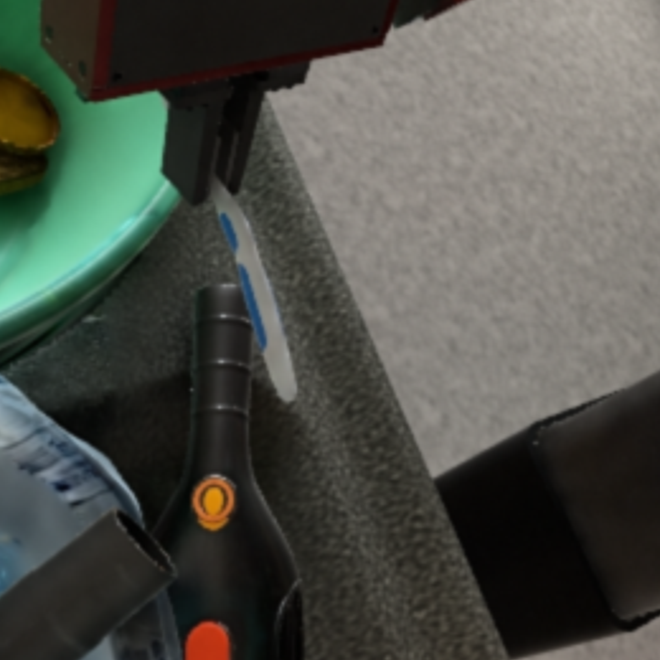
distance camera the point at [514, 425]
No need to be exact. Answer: Around 70 in.
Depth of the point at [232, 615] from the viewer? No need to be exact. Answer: Approximately 20 in.
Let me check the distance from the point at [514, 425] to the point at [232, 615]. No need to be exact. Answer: About 52 in.
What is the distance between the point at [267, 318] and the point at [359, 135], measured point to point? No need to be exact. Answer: Best guess: 59 in.
